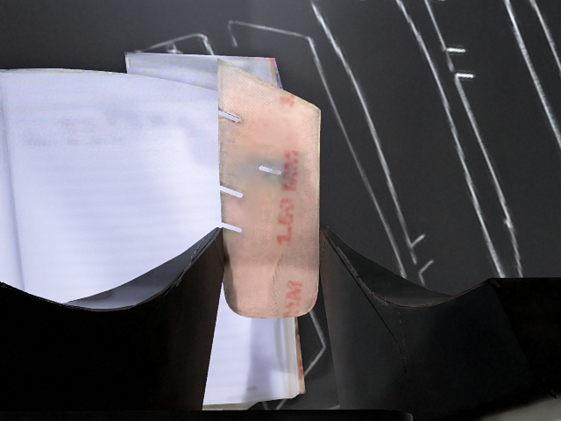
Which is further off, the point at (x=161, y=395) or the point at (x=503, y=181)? point at (x=503, y=181)
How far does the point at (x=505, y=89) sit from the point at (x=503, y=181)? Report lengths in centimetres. 6
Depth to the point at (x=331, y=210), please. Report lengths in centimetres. 21
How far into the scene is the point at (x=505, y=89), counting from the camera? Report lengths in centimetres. 21
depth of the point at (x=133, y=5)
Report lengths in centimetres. 21
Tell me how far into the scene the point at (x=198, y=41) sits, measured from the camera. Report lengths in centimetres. 21
